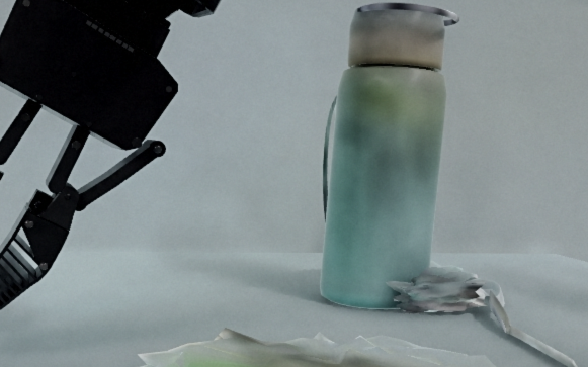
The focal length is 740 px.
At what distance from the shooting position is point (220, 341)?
0.384 metres

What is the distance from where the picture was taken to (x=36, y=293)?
0.519m

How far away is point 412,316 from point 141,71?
25.0cm

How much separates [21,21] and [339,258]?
26.4 centimetres

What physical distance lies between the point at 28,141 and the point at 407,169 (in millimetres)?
379

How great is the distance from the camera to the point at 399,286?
0.502 m

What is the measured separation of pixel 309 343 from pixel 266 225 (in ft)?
1.259

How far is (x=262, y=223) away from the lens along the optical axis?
0.767 metres

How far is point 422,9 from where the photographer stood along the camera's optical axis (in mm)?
489

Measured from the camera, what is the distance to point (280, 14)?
0.761 m

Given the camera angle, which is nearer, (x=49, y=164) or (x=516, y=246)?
(x=49, y=164)

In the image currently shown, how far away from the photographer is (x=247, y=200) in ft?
2.497

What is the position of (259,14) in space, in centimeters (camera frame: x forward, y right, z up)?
(75.5, -3.4, 16.9)

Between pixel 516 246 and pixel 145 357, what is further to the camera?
pixel 516 246

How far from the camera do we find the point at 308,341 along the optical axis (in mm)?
392

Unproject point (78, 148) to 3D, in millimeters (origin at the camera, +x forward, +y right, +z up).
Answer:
(366, -104, 17)

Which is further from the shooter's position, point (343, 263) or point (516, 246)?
point (516, 246)
